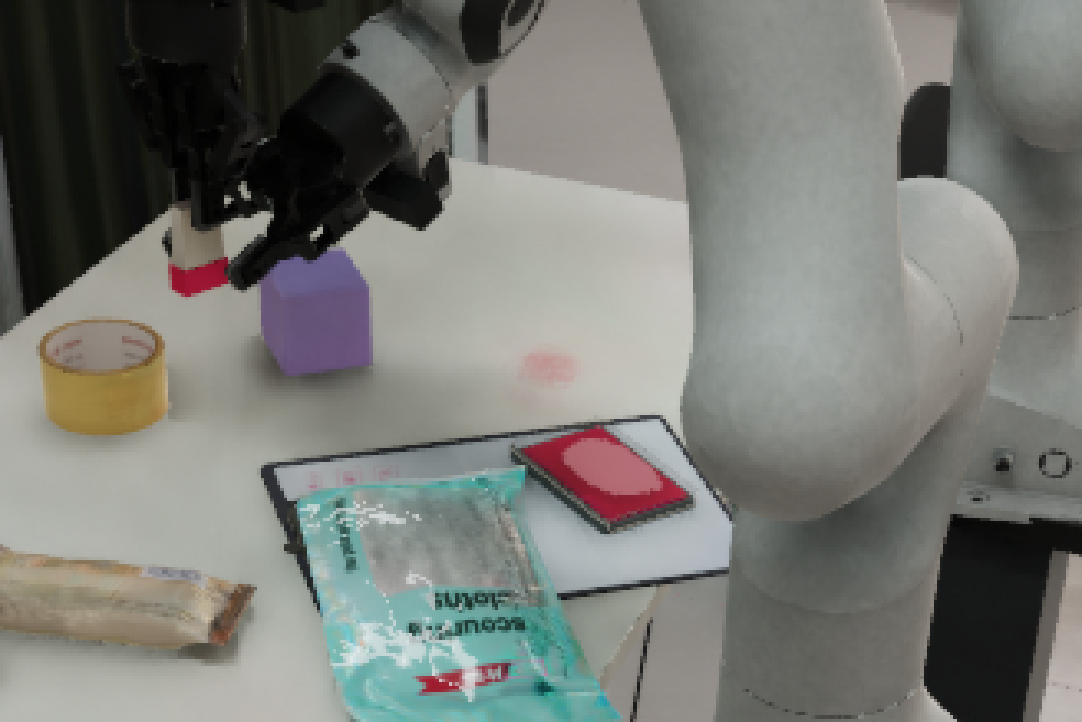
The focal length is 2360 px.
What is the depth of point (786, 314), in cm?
106.4
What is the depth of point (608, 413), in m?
1.78
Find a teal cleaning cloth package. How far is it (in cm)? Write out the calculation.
Pixel: (443, 637)
Endpoints: (327, 639), (553, 589)
Apparent size = √((553 − 327)² + (639 − 589)²) = 231 px
Actual size ≈ 15.5 cm
Depth = focal length × actual size ÷ apparent size = 2360 × 15.5 ÷ 231 = 158.4 cm
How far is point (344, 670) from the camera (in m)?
1.46
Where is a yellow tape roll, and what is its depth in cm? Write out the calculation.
Pixel: (84, 367)
Endpoints: (39, 377), (168, 377)
Apparent size = 168 − 39 = 129 px
Actual size ≈ 8.7 cm
Depth = focal length × actual size ÷ apparent size = 2360 × 8.7 ÷ 129 = 159.2 cm
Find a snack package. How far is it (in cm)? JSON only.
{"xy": [123, 611], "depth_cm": 146.4}
